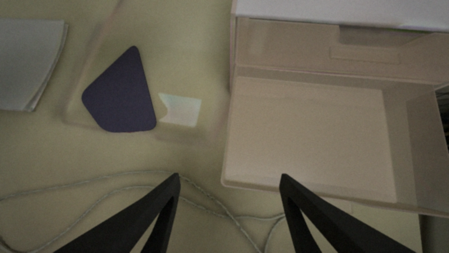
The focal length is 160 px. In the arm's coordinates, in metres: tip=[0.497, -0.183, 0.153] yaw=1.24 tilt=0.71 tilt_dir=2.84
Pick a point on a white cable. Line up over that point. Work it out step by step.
White cable: at (4, 197)
Going straight down, the gripper lands at: (229, 174)
Error right in the image ≈ -0.304 m
Error up in the image ≈ -0.033 m
Image right, in the arm's axes = (cos(yaw), sin(yaw)) = (cos(1.24), sin(1.24)) = (0.325, 0.946)
Image up, in the arm's axes = (-sin(yaw), cos(yaw)) = (-0.946, 0.325)
Move = error right · image right + error up · image up = -0.304 · (0.325, 0.946) + (-0.033) · (-0.946, 0.325) = (-0.068, -0.298) m
New position = tip + move = (0.497, -0.183) + (-0.068, -0.298) = (0.429, -0.481) m
Length of the move = √((-0.068)² + (-0.298)²) = 0.306 m
Lined up before moving (within 0.02 m)? 0.306 ≥ 0.02, so no
